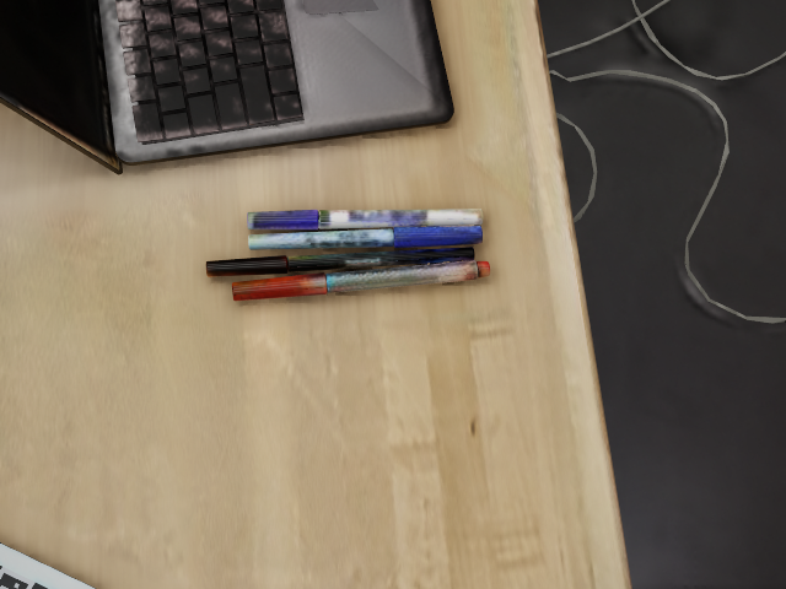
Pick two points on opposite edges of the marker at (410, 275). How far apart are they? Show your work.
Actual span ≈ 9.8 cm
Edge pixels: (326, 283), (489, 268)
Span in pixels = √((489 − 326)² + (283 − 268)²) = 164 px
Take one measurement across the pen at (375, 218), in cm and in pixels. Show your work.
Actual span ≈ 14.2 cm
Edge pixels: (247, 220), (482, 218)
Span in pixels = √((482 − 247)² + (220 − 218)²) = 235 px
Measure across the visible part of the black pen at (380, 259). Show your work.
Actual span ≈ 11.2 cm
Edge pixels: (287, 264), (475, 254)
Span in pixels = √((475 − 287)² + (264 − 254)²) = 188 px
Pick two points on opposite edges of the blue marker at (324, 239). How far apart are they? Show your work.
Actual span ≈ 8.7 cm
Edge pixels: (248, 243), (394, 237)
Span in pixels = √((394 − 248)² + (243 − 237)²) = 146 px
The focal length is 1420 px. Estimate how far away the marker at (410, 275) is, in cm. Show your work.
Distance from the camera = focal length × actual span / span in pixels = 1420 × 9.8 / 164 = 84.9 cm
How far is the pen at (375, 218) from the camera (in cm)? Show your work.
Distance from the camera = focal length × actual span / span in pixels = 1420 × 14.2 / 235 = 85.8 cm
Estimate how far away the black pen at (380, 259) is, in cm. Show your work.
Distance from the camera = focal length × actual span / span in pixels = 1420 × 11.2 / 188 = 84.6 cm
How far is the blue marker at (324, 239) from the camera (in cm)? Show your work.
Distance from the camera = focal length × actual span / span in pixels = 1420 × 8.7 / 146 = 84.6 cm
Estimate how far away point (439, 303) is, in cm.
84.3
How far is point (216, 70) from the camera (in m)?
0.892
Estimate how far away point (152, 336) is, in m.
0.824
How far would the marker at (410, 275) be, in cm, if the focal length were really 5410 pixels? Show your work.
Distance from the camera = focal length × actual span / span in pixels = 5410 × 9.8 / 164 = 323.3 cm
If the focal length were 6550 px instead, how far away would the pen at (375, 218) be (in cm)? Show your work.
Distance from the camera = focal length × actual span / span in pixels = 6550 × 14.2 / 235 = 395.8 cm
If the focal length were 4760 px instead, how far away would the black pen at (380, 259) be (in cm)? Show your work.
Distance from the camera = focal length × actual span / span in pixels = 4760 × 11.2 / 188 = 283.6 cm
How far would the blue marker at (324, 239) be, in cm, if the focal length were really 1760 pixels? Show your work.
Distance from the camera = focal length × actual span / span in pixels = 1760 × 8.7 / 146 = 104.9 cm
